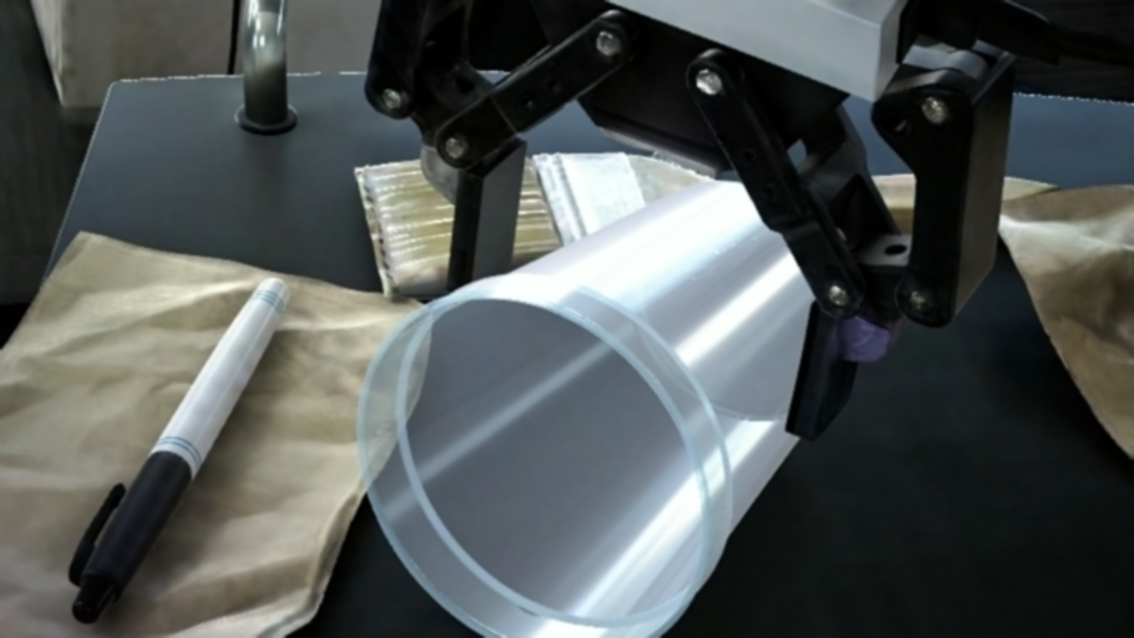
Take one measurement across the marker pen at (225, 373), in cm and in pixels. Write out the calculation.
Real size: about 1.1 cm
Endpoints: (206, 363), (245, 385)
Apparent size = sqrt((245 - 206)^2 + (385 - 363)^2) = 45 px
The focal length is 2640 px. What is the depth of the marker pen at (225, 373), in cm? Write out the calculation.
Depth = focal length * real size / apparent size = 2640 * 1.1 / 45 = 64.5 cm
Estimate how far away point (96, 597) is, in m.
0.596
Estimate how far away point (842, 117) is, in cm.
59.7
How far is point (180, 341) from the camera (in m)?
0.693
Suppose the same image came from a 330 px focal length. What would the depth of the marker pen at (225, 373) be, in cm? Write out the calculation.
Depth = focal length * real size / apparent size = 330 * 1.1 / 45 = 8.1 cm
